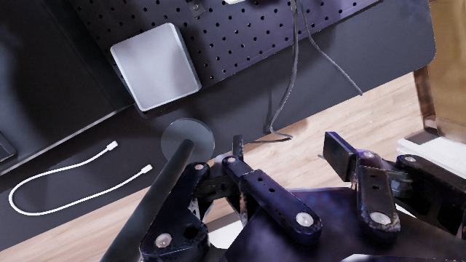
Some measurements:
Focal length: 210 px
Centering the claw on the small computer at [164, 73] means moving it one hundred sixty millimetres left and thirty millimetres up.
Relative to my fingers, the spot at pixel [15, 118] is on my left.
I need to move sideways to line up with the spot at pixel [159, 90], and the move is one hundred seventy-three millimetres left.
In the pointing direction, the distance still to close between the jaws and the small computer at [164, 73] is two hundred nine millimetres.
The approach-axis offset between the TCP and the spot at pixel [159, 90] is two hundred seven millimetres.
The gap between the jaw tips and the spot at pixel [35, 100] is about three hundred ninety-five millimetres.
